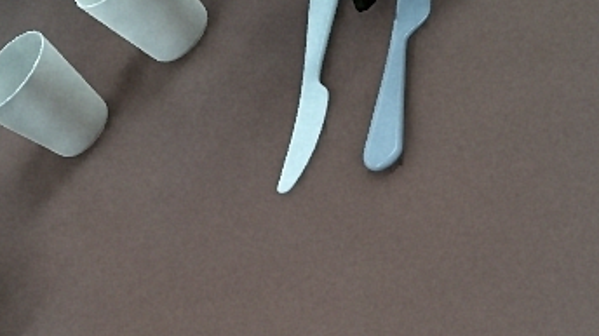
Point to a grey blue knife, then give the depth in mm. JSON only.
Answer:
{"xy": [408, 9], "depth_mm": 475}

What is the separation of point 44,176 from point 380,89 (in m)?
0.320

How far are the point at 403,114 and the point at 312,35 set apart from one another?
0.360ft

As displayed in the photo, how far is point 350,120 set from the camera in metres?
0.456

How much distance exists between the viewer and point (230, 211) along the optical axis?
0.472 metres

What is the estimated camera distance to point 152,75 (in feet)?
2.008

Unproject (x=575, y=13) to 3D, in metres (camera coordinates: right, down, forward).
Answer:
(0.142, -0.080, 0.406)

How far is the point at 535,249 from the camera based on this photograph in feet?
1.137

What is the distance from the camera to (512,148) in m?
0.382

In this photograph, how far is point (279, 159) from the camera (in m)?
0.473

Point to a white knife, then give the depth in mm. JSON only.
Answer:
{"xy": [316, 98], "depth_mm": 478}

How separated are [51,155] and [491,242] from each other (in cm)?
41.1

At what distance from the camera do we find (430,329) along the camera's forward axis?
353 mm

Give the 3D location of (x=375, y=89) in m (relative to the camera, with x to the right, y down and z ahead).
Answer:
(0.045, -0.047, 0.459)

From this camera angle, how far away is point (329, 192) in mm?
434

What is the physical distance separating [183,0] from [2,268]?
25.4cm
